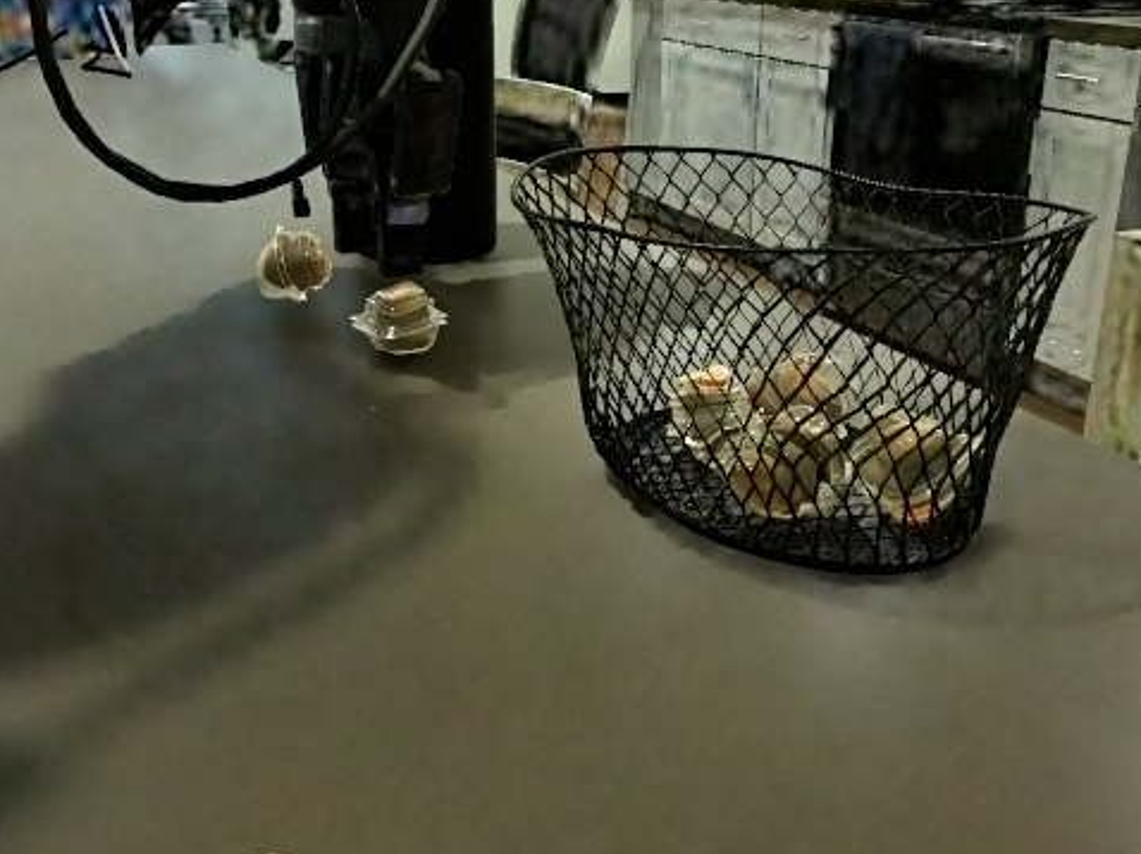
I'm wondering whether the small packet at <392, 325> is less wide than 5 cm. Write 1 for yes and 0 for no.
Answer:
1
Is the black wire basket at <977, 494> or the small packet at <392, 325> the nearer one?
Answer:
the black wire basket
